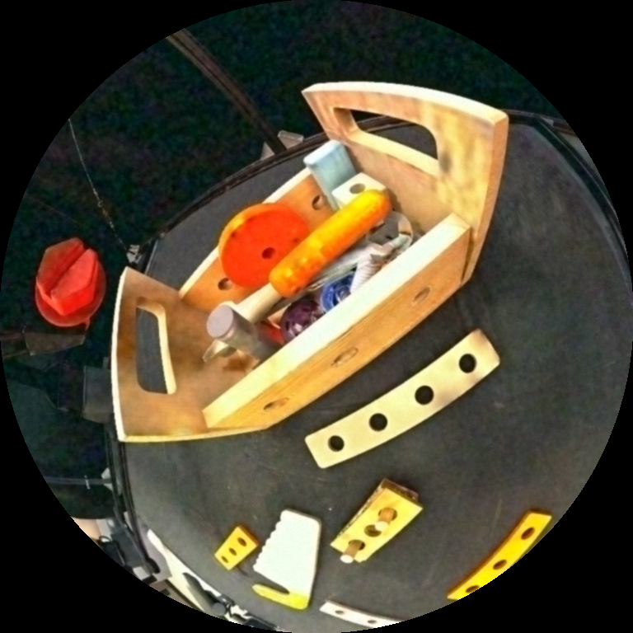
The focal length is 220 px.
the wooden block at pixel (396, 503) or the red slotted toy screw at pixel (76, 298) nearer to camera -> The red slotted toy screw.
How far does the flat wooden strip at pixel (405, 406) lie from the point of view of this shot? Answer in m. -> Approximately 0.128 m.
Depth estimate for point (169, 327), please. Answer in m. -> Approximately 0.134 m.
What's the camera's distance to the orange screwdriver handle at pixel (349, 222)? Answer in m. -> Approximately 0.107 m.
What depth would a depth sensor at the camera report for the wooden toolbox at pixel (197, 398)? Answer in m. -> Approximately 0.118 m.
